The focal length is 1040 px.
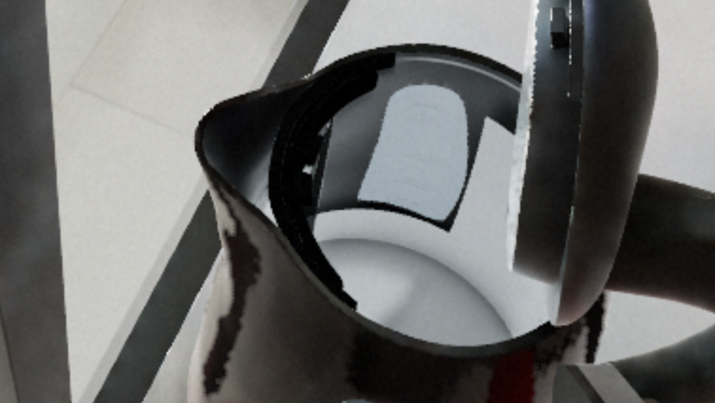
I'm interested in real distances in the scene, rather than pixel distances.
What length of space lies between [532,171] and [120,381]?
92.2cm

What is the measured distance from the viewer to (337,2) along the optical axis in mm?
1436

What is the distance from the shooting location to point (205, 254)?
1.201 meters

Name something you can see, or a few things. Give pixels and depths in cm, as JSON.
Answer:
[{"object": "black kettle", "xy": [411, 390], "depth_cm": 31.3}]

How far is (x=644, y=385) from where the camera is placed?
16.61 inches

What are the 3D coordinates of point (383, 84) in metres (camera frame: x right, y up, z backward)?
(0.009, 0.042, -0.380)

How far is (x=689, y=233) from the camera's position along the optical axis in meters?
0.322

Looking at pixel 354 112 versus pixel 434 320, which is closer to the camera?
pixel 354 112

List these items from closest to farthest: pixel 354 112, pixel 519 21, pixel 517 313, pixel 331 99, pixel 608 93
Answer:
1. pixel 608 93
2. pixel 331 99
3. pixel 354 112
4. pixel 517 313
5. pixel 519 21

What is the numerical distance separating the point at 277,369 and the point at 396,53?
4.46 inches

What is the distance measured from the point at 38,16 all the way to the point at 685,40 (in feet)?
1.529

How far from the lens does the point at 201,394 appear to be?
422 mm

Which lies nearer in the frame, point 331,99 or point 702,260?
point 702,260

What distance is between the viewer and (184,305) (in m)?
1.163

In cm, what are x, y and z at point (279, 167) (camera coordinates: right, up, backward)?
(-2.4, 1.1, -32.3)

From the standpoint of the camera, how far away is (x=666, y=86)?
64.7 centimetres

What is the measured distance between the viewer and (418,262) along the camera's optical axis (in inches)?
19.93

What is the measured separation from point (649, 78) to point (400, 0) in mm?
390
